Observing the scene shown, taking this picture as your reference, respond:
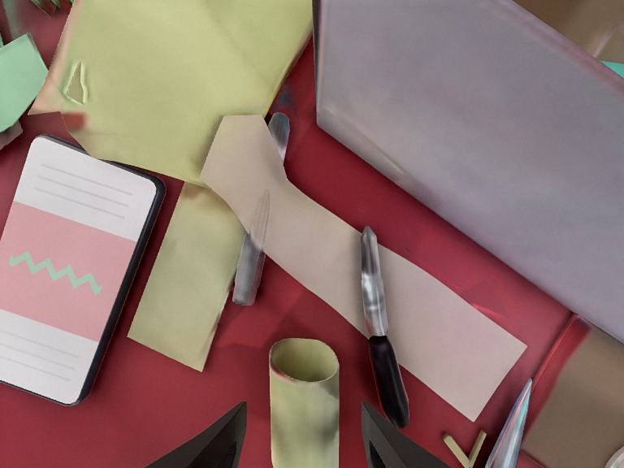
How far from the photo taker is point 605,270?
0.08 meters

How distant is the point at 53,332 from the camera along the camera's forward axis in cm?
12.4

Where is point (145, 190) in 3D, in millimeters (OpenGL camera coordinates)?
(-96, 25, -124)

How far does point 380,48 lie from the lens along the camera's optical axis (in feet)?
0.20

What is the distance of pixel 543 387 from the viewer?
0.13 metres

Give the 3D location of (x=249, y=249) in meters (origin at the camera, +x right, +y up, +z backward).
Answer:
(-0.035, -0.008, -0.120)

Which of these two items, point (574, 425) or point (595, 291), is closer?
point (595, 291)

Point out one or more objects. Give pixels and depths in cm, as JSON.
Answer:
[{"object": "beige paper strip", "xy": [297, 218], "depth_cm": 12.5}, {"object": "small yellow paper sheet", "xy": [203, 236], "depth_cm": 13.0}, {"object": "small beige strips", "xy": [461, 456], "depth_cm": 12.7}, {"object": "yellow paper roll", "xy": [309, 365], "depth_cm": 13.1}]

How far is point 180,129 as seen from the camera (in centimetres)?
11.1

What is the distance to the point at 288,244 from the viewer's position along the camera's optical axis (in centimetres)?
12.6

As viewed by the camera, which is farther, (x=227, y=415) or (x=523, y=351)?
(x=523, y=351)

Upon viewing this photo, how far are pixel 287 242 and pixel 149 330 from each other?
100mm

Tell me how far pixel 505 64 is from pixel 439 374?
5.91 inches

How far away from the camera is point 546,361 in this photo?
0.418ft

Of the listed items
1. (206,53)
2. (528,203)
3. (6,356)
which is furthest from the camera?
(6,356)

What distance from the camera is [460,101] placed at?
6.1 cm

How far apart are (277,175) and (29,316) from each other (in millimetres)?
165

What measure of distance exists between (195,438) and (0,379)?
150mm
